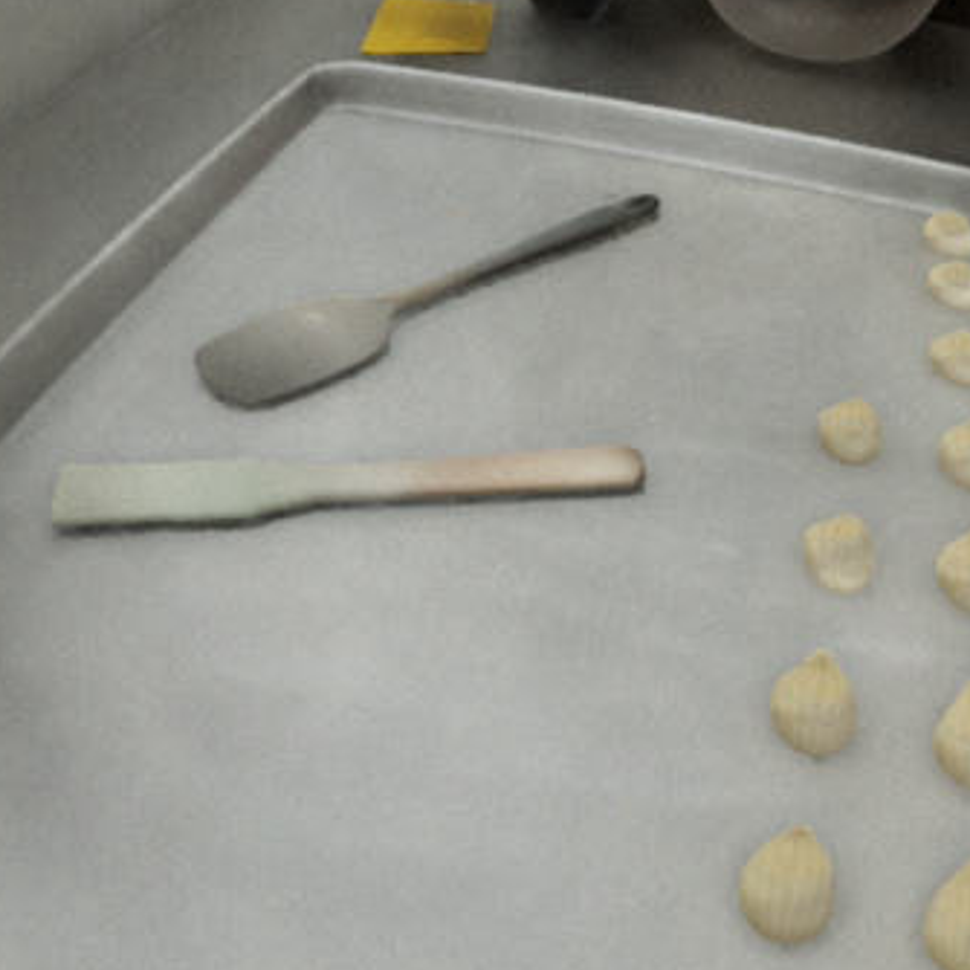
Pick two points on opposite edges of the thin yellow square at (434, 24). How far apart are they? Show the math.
Actual size ~ 8.9 cm
Edge pixels: (374, 24), (491, 24)
Apparent size = 491 - 374 = 117 px
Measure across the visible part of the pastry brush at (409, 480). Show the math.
Actual size ~ 22.5 cm
Edge pixels: (52, 496), (645, 470)
Apparent size = sqrt((645 - 52)**2 + (496 - 470)**2) = 594 px
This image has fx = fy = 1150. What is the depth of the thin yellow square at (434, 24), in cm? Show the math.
Depth = focal length * actual size / apparent size = 1150 * 8.9 / 117 = 87.5 cm
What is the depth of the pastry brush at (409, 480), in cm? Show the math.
Depth = focal length * actual size / apparent size = 1150 * 22.5 / 594 = 43.6 cm
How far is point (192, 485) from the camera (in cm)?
41.5
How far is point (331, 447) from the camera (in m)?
0.451
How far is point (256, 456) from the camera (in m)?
0.444
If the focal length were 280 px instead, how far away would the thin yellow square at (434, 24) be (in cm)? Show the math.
Depth = focal length * actual size / apparent size = 280 * 8.9 / 117 = 21.3 cm
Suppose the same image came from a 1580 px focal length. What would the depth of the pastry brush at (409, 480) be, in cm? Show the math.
Depth = focal length * actual size / apparent size = 1580 * 22.5 / 594 = 59.8 cm
